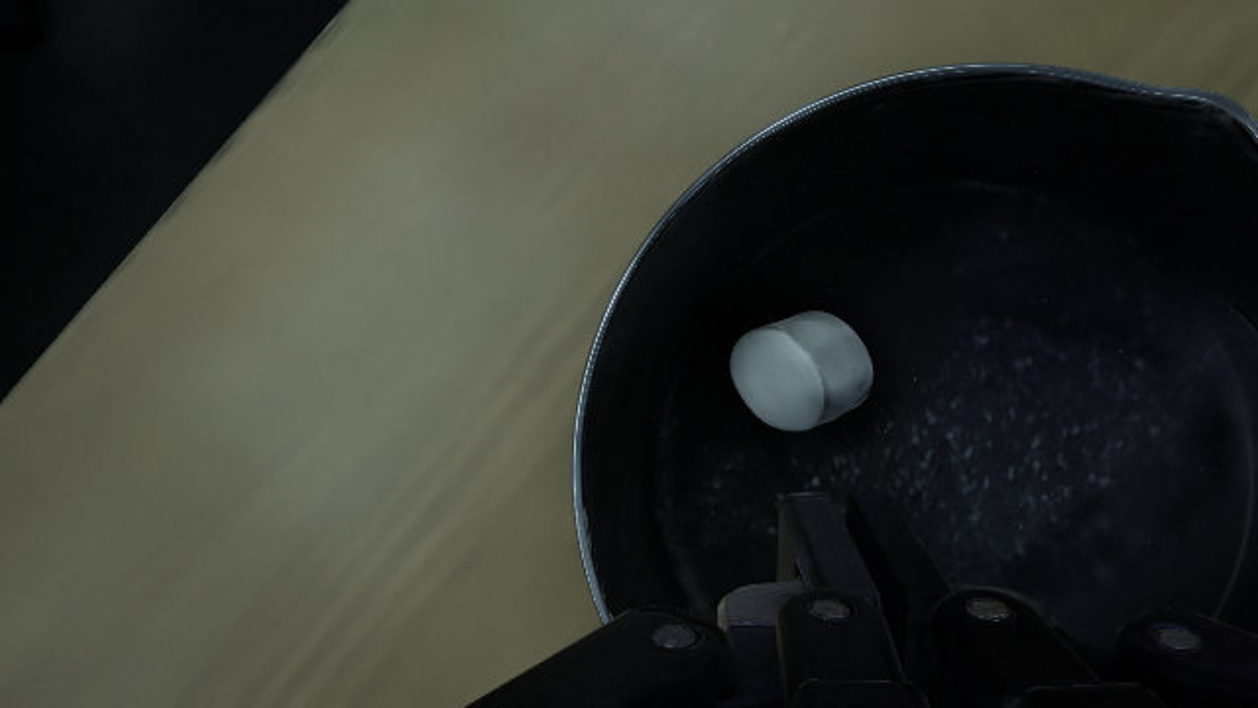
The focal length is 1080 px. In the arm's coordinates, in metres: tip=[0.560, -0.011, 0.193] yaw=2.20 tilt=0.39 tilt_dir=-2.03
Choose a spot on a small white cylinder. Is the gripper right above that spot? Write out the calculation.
Small white cylinder: pixel (828, 356)
Where the gripper would land: (835, 517)
Offset right in the image ≈ -0.001 m
Offset up in the image ≈ 0.040 m
Image right, in the arm's axes = (cos(yaw), sin(yaw)) = (cos(2.20), sin(2.20)) = (-0.589, 0.808)
Image up, in the arm's axes = (-sin(yaw), cos(yaw)) = (-0.808, -0.589)
Move = offset right × image right + offset up × image up = -0.001 × (-0.589, 0.808) + 0.040 × (-0.808, -0.589) = (-0.032, -0.024) m
Target = tip + move = (0.560, -0.011) + (-0.032, -0.024) = (0.528, -0.035) m
Distance to move = √((-0.032)² + (-0.024)²) = 0.040 m
Lined up (within 0.02 m)? 0.040 ≥ 0.02, so no
